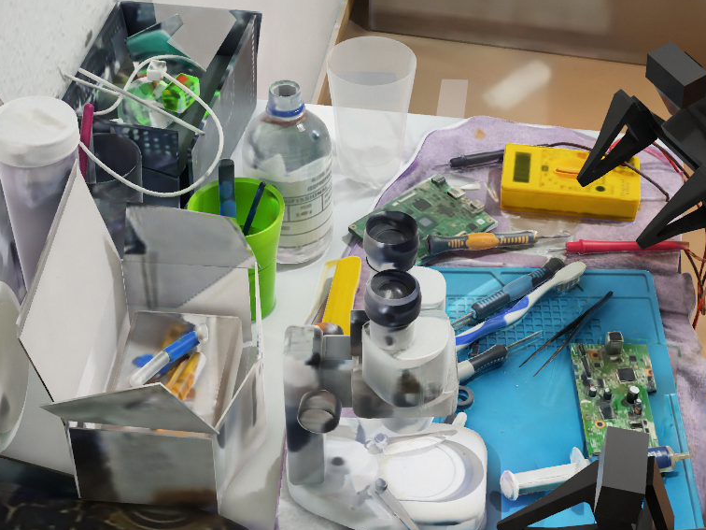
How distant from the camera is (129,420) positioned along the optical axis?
0.990 meters

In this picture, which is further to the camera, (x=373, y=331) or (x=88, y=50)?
(x=88, y=50)

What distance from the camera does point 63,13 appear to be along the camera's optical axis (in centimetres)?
126.0

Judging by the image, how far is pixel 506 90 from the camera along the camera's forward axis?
9.334 ft

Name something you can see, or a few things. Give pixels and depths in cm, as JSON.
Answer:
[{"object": "white stereo microscope", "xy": [364, 481], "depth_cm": 103.5}, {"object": "open cardboard box", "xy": [185, 245], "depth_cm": 111.8}, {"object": "clear drinking cup", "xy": [360, 88], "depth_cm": 126.1}]

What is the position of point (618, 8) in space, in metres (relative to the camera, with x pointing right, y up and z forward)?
(0.524, 0.505, 2.833)

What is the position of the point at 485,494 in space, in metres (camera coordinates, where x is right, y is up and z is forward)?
(0.095, -0.165, 1.029)

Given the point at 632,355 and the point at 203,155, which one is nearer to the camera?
the point at 632,355

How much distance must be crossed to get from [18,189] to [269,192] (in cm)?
21.5

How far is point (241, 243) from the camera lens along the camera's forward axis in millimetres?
1113

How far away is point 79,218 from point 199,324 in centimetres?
13.1

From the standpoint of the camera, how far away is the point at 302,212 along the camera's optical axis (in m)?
1.217

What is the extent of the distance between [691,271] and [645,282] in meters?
1.249

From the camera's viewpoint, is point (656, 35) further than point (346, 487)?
Yes

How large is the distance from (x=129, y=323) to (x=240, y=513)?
21.2 cm

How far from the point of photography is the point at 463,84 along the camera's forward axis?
2.857 meters

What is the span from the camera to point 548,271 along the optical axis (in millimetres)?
1222

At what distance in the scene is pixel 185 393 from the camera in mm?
1079
